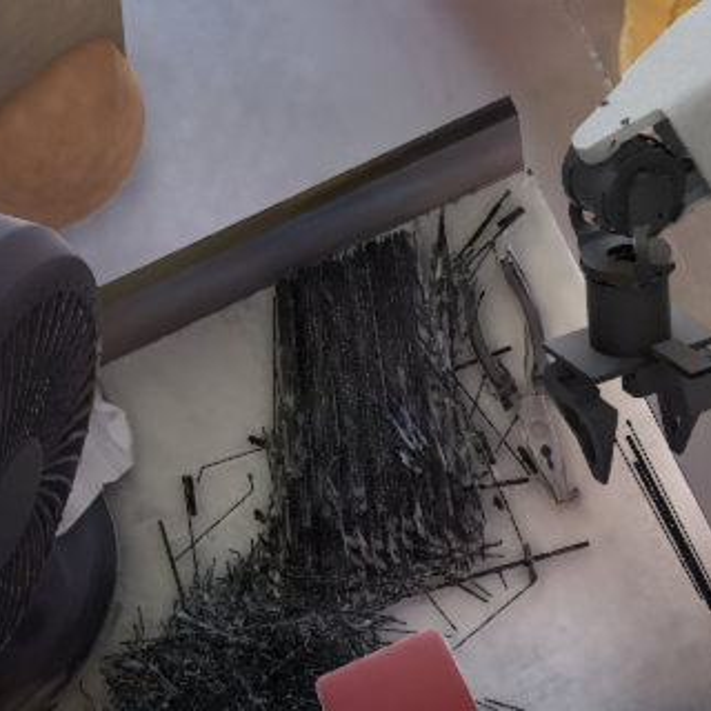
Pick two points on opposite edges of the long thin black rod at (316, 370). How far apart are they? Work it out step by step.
True size ≈ 13.6 cm
Edges: (308, 284), (326, 461)
Apparent size = sqrt((326 - 308)^2 + (461 - 284)^2) = 178 px
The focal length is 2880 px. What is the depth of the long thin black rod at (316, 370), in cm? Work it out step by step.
Distance from the camera = focal length * true size / apparent size = 2880 * 13.6 / 178 = 220.0 cm
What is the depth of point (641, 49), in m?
2.896
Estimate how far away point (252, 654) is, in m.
2.056
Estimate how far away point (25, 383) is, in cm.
177.2
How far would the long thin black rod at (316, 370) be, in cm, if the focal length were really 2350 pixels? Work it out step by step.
Distance from the camera = focal length * true size / apparent size = 2350 * 13.6 / 178 = 179.6 cm
